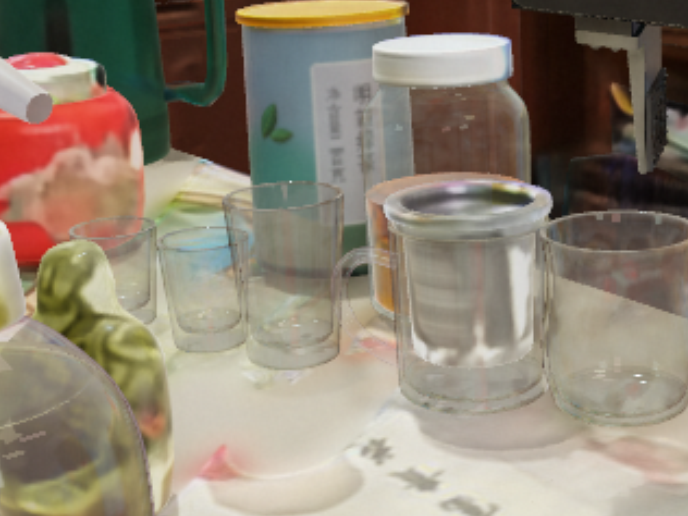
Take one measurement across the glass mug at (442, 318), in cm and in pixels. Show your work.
True size ≈ 8.0 cm
Edge pixels: (440, 239), (445, 413)
Size in pixels = sqrt((445 - 440)^2 + (413 - 239)^2) = 174 px
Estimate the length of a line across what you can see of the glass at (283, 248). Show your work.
True size ≈ 9.7 cm
Edge pixels: (283, 182), (283, 369)
Size in pixels = 369 - 182 = 187 px
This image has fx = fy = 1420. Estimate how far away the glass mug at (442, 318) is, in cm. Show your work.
Distance from the camera = focal length * true size / size in pixels = 1420 * 8.0 / 174 = 65.3 cm
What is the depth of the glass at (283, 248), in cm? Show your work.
Distance from the camera = focal length * true size / size in pixels = 1420 * 9.7 / 187 = 73.7 cm
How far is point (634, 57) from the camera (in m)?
0.56
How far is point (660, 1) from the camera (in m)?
0.53
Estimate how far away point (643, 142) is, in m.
0.58
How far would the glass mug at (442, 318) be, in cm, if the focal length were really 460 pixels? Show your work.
Distance from the camera = focal length * true size / size in pixels = 460 * 8.0 / 174 = 21.1 cm
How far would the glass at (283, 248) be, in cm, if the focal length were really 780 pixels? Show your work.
Distance from the camera = focal length * true size / size in pixels = 780 * 9.7 / 187 = 40.5 cm
